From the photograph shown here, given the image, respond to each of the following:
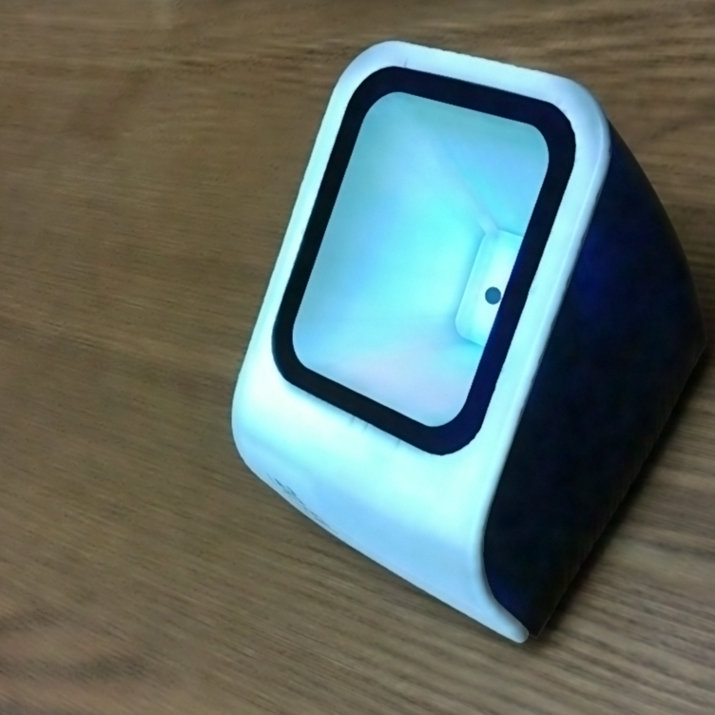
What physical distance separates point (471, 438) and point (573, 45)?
0.607 ft

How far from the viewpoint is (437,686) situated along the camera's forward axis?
1.132 ft

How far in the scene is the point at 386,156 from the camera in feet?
1.12

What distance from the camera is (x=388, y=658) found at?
0.36 metres

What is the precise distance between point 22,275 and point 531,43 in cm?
22.0

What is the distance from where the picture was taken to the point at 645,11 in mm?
423

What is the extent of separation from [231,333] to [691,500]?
17.8 cm

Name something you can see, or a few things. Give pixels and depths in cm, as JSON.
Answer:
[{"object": "barcode scanner", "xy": [512, 372], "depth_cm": 29.2}]

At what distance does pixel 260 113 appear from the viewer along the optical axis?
0.50m

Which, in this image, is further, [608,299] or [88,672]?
[88,672]

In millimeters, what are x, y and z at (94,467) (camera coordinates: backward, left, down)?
(-454, 89, 37)

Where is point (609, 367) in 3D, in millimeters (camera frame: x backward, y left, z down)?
(-309, -58, 2)

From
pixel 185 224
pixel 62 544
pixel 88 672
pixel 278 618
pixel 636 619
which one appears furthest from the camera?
pixel 185 224

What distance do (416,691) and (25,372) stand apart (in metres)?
0.22

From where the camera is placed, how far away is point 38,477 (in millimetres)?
467

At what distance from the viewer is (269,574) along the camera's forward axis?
0.39 meters

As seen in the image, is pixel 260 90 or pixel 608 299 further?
pixel 260 90

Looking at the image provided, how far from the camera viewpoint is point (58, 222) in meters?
0.54
